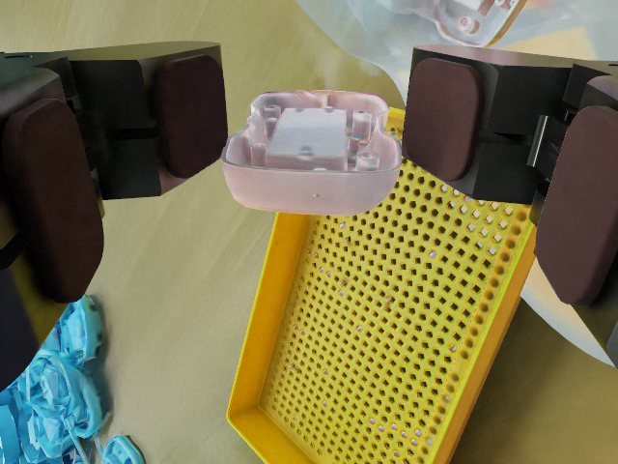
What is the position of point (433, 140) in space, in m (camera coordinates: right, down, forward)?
(0.035, -0.025, 0.119)

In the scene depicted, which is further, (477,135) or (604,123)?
(477,135)

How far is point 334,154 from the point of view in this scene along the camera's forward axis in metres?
0.136

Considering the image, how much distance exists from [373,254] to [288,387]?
0.412ft

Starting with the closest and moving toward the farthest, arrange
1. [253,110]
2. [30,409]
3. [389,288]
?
[253,110]
[389,288]
[30,409]

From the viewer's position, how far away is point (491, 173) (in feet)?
0.350

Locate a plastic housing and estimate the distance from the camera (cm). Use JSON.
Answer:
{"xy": [284, 167], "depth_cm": 13.7}

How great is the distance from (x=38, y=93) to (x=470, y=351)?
0.217 m

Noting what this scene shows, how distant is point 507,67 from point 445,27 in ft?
0.503

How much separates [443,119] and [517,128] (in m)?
0.019

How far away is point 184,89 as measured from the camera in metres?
0.107

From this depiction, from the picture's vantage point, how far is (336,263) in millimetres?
279

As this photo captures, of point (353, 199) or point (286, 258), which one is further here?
point (286, 258)

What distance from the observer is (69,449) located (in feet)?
1.907

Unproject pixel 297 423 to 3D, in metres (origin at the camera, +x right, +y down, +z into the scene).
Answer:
(-0.008, 0.139, 0.308)

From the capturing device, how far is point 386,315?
25.4 cm

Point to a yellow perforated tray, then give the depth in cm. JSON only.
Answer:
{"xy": [287, 288], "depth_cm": 30.7}

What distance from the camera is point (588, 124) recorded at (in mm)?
66

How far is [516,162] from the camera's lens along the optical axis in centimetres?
10.4
